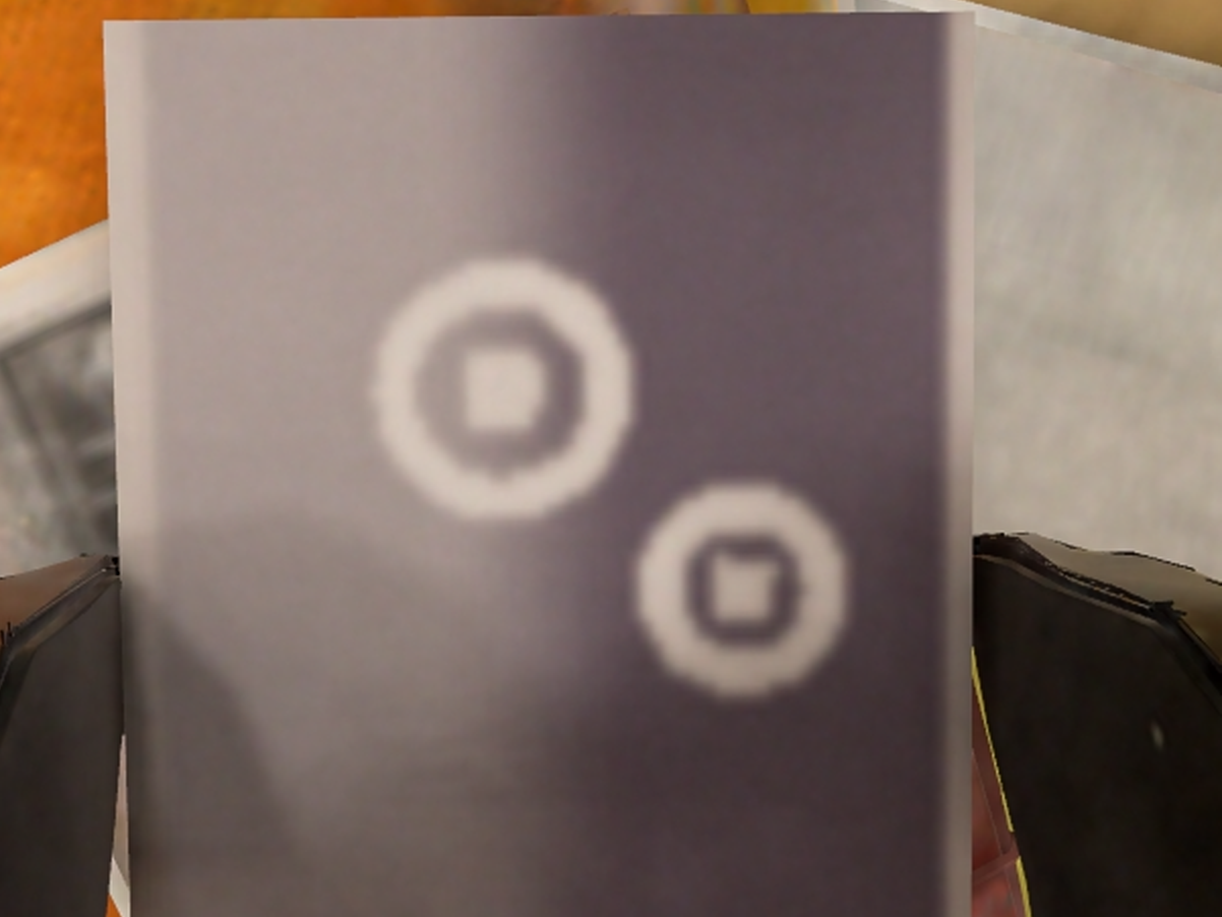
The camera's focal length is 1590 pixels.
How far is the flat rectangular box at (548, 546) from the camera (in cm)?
10.3
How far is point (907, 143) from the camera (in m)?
0.101
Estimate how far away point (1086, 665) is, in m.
0.088
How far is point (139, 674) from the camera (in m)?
0.102
